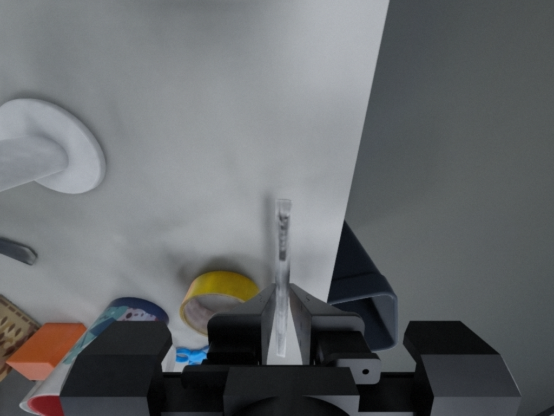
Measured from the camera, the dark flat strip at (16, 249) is eight inches away.
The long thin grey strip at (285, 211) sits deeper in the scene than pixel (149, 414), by two inches.
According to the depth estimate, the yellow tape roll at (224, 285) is eight inches from the camera.
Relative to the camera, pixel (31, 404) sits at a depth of seven inches.
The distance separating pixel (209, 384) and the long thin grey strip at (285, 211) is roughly four inches.
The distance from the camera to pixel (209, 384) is three inches.
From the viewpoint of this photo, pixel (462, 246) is fifty inches away.
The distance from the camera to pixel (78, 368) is three inches.
